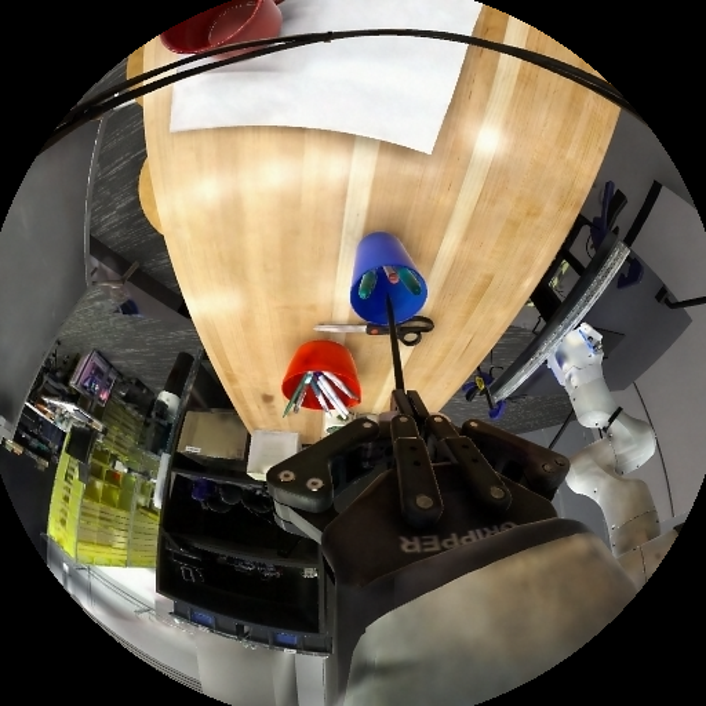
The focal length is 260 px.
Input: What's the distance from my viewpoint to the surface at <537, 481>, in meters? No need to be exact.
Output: 0.08 meters
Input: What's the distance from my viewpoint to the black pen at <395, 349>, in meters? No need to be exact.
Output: 0.20 meters
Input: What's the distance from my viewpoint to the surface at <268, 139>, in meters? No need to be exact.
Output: 0.20 meters
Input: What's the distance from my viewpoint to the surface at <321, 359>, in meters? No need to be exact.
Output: 0.40 meters
